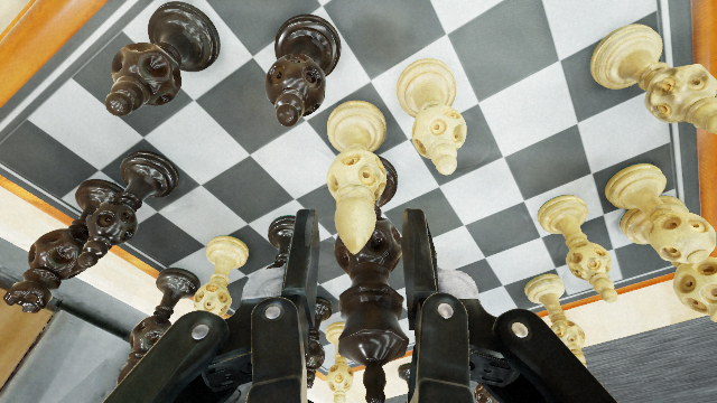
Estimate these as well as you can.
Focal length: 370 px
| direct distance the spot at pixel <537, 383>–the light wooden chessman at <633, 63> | 14.4cm |
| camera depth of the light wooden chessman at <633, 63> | 15.8cm |
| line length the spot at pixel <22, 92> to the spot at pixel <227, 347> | 18.1cm |
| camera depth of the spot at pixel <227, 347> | 9.5cm |
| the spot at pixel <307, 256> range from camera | 11.6cm |
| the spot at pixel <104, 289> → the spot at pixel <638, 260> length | 43.0cm |
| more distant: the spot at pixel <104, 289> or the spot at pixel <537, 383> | The spot at pixel <104, 289> |
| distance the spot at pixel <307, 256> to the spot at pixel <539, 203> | 17.6cm |
